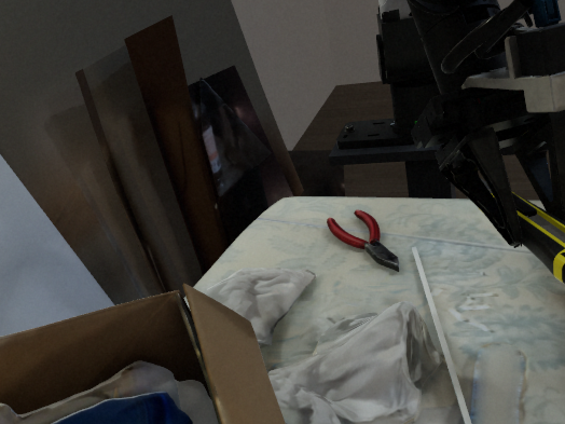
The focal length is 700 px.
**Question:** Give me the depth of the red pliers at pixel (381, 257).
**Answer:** The depth is 62.0 centimetres.

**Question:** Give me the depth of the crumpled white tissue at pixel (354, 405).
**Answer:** The depth is 46.0 centimetres.

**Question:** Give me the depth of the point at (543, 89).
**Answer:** The depth is 38.3 centimetres.

